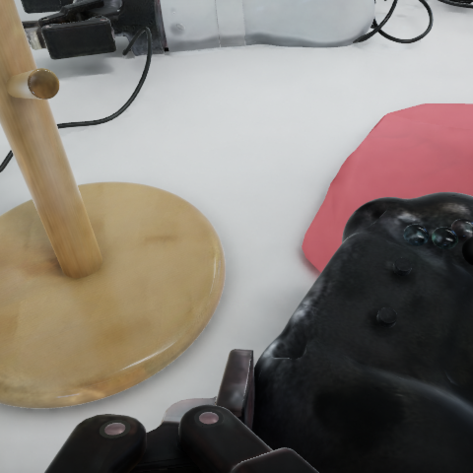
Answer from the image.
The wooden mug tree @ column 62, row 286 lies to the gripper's left.
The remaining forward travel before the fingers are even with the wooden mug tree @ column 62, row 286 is 12.3 cm.
